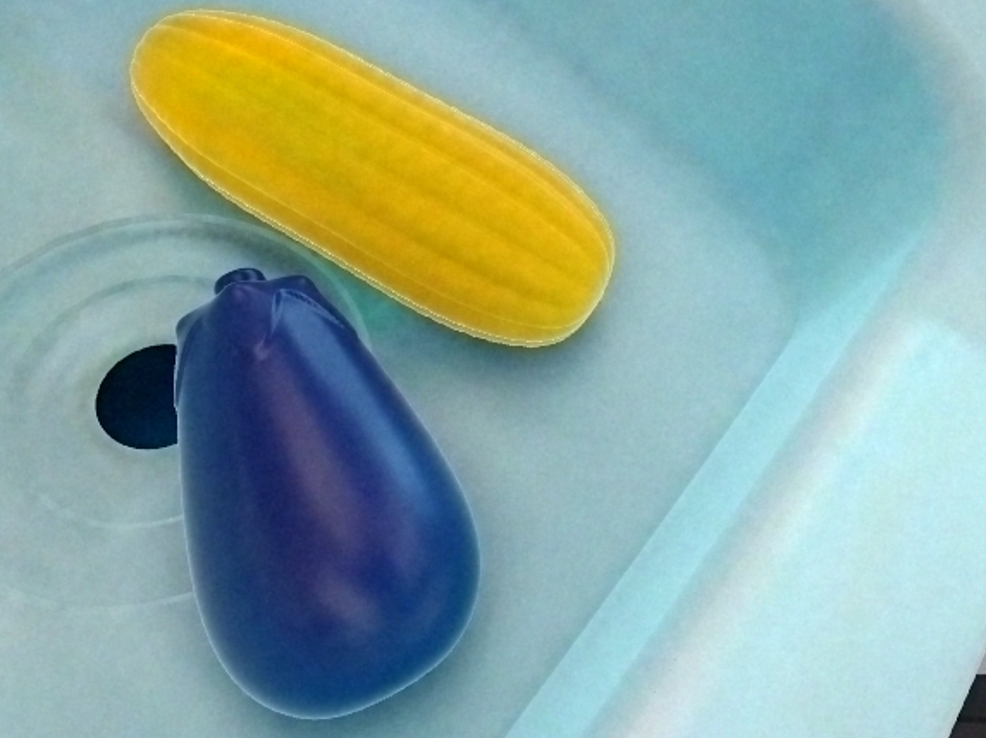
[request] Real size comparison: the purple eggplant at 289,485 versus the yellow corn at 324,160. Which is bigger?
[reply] yellow corn
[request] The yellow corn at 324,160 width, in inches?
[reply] 1.2
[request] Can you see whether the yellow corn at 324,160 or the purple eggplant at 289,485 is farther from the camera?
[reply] yellow corn
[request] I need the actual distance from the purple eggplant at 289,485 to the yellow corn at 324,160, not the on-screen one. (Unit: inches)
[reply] 2.0
